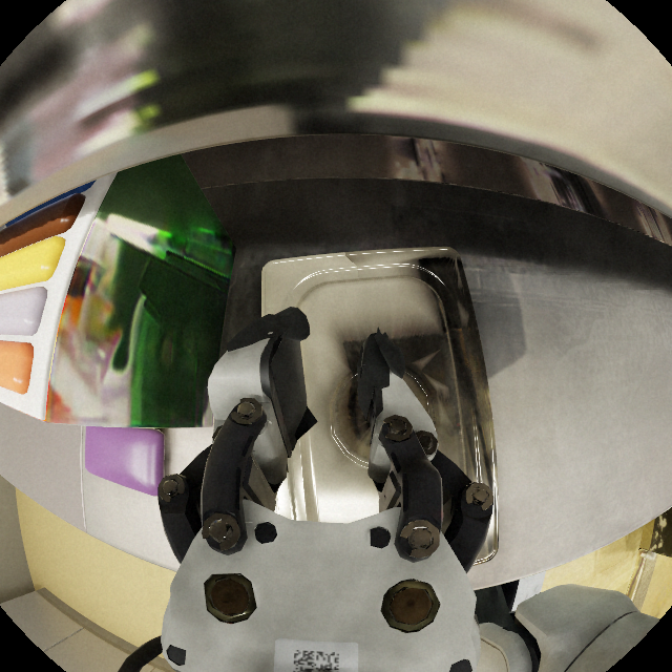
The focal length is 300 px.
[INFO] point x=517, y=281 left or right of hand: Right.
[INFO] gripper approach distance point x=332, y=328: 7.1 cm.
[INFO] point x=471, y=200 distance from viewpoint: 27.2 cm.
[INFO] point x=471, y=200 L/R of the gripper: Right.
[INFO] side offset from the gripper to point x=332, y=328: Left 0.4 cm.
